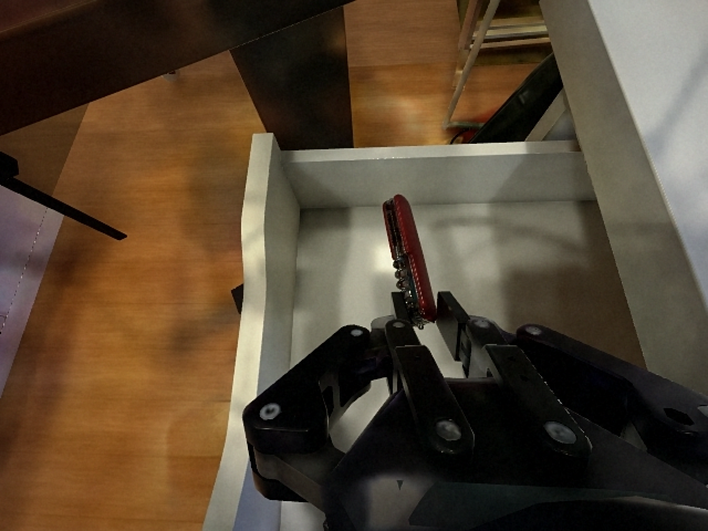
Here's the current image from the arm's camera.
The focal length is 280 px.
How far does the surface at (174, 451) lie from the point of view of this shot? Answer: 756 millimeters
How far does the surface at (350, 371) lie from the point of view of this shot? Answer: 118 millimeters
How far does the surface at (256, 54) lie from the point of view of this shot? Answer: 235 millimeters
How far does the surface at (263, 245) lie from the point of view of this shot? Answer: 188 millimeters
